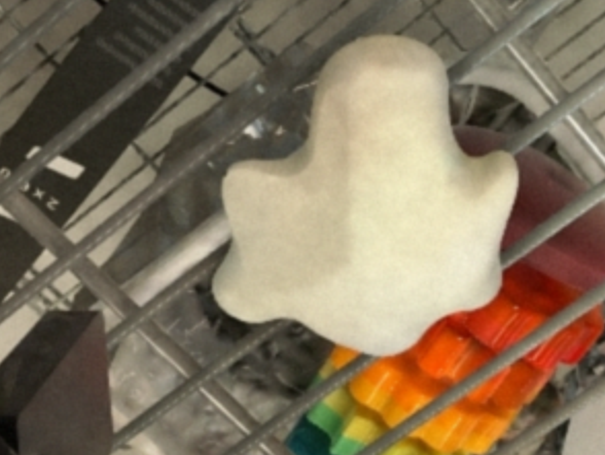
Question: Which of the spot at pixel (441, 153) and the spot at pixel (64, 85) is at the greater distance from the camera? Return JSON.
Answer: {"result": "spot at pixel (64, 85)"}

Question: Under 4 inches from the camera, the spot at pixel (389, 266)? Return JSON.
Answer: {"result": false}

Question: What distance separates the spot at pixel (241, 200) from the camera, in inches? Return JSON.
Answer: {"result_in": 9.5}

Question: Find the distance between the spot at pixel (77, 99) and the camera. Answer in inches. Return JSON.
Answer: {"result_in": 29.8}

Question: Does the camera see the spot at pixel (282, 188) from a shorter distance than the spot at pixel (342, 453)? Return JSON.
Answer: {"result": true}

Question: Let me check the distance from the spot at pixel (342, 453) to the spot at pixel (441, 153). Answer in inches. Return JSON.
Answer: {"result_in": 20.4}

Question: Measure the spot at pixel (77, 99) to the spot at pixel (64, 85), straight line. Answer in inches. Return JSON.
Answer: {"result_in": 0.4}

